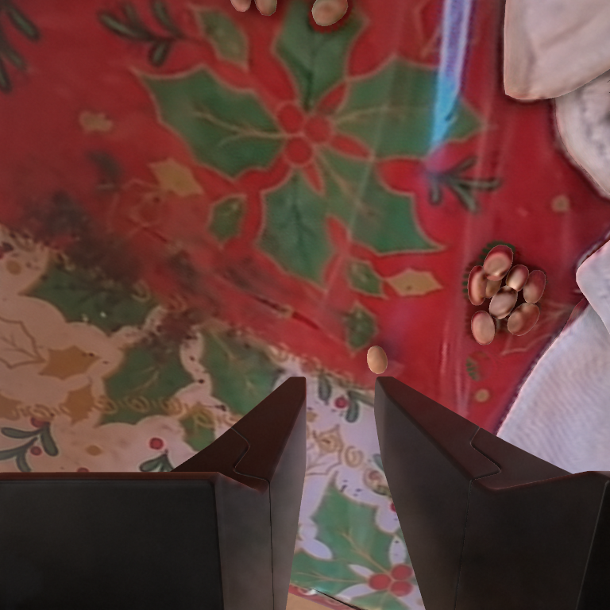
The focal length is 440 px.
pointing at the bean @ (496, 260): required horizontal and vertical move
Right 4.7 cm; up 2.9 cm.

What move in the plane at right angles to the fingers makes the tool tip face the surface at (577, 40) head-on?
Right 5.4 cm; up 8.4 cm.

Are the jaws nearer the tan bean @ (377, 364) or the surface at (521, 431)?
The tan bean @ (377, 364).

wrist view, how much up or down to line the jaws with the surface at (599, 82)?
Up 7.7 cm.

how far forward must the claw go to be level with the bean @ (496, 260)
2.8 cm.

